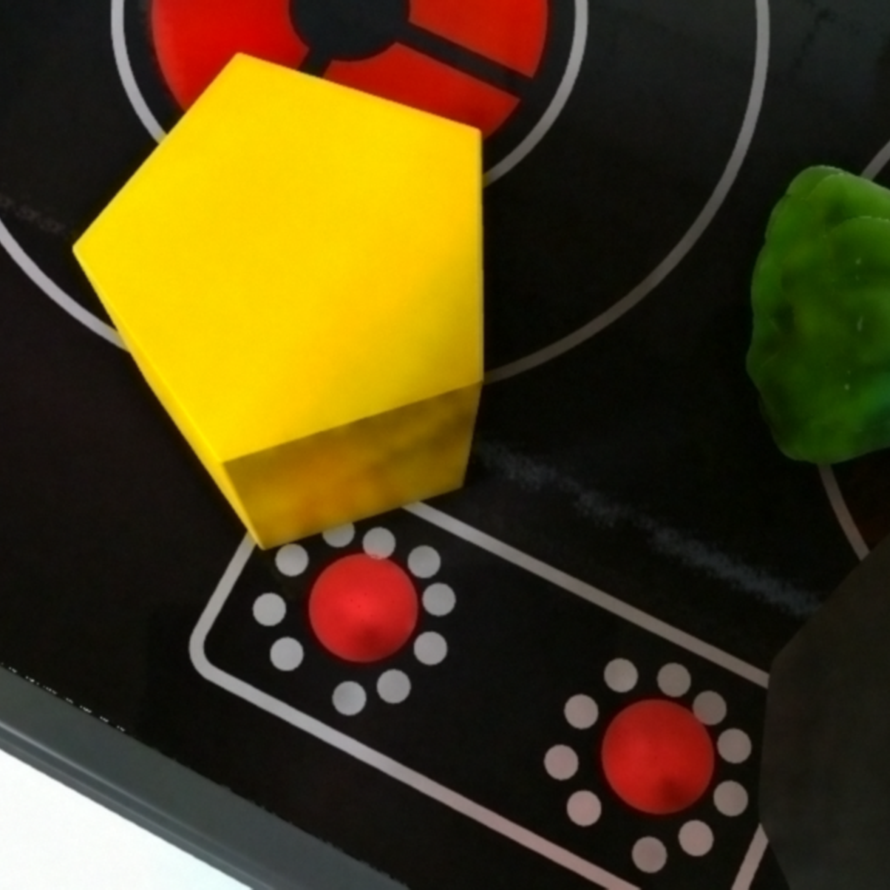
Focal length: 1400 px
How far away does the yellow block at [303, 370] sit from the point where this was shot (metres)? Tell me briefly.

From where the picture was taken, the yellow block at [303, 370] is about 0.125 m away.

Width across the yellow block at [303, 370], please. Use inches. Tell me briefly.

For the yellow block at [303, 370], the width is 1.4 in.

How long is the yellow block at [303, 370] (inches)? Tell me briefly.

The estimated length of the yellow block at [303, 370] is 2.0 in.

